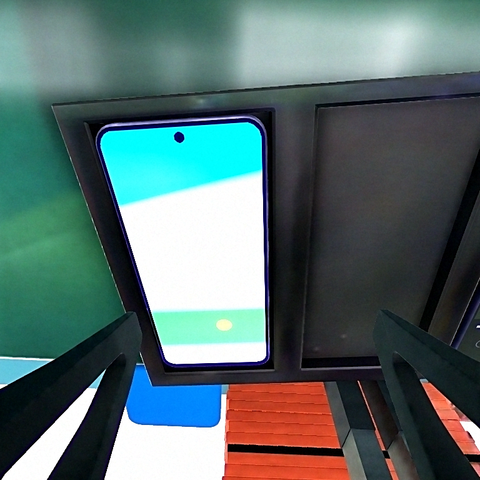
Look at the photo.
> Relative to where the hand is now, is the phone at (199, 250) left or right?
Confirmed: left.
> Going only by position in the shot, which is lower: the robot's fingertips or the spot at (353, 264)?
The robot's fingertips are lower in the shot.
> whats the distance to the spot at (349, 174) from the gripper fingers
It's 8.7 centimetres.
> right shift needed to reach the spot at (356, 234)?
yes
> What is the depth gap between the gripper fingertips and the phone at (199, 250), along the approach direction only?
I'd say 4.8 centimetres.
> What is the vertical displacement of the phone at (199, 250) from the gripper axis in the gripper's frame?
Looks like 0.3 centimetres up.
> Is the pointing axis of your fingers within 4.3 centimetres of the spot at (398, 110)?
no
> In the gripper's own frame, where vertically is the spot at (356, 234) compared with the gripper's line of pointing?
Estimate: 0.7 centimetres up.
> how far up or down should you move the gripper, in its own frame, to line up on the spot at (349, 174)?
Shift 4.2 centimetres up.
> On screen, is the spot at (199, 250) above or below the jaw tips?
In the 2D image, the spot at (199, 250) is above the jaw tips.
